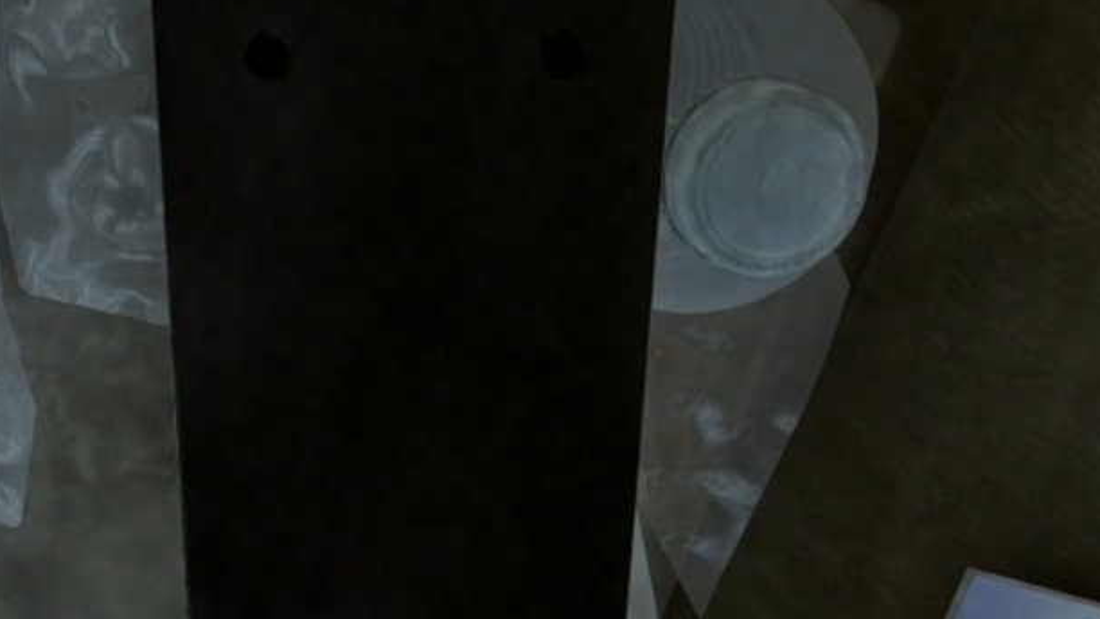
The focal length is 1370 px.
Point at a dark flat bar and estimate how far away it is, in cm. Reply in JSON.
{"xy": [401, 207], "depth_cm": 13.1}
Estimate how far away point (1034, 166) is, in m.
0.315
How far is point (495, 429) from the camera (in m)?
0.140
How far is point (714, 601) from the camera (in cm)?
42.8
